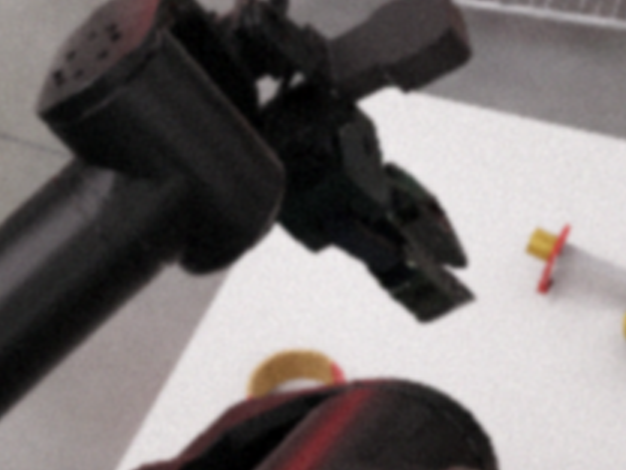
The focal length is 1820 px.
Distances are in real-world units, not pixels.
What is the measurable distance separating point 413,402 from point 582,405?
65.7cm

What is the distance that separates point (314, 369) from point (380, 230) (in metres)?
0.328

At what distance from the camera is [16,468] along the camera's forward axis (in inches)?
92.55

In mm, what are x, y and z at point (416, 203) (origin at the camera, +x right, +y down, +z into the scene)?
(65, -20, 1139)

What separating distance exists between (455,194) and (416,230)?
379mm

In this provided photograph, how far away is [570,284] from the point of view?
145.6cm

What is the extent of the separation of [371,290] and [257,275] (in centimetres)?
9.6

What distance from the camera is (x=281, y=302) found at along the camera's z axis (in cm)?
146.7

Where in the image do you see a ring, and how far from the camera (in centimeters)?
(311, 363), 139.6 centimeters

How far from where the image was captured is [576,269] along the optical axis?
144.1 cm

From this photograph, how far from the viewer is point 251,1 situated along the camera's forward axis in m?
0.982

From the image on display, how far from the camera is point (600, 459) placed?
4.406ft

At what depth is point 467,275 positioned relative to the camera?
4.824 ft

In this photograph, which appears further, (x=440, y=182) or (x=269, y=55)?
(x=440, y=182)

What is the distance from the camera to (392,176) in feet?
3.720

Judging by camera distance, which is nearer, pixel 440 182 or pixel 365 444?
pixel 365 444

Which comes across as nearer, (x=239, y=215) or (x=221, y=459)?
(x=221, y=459)

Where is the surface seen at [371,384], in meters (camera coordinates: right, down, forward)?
(0.024, 0.062, 0.756)
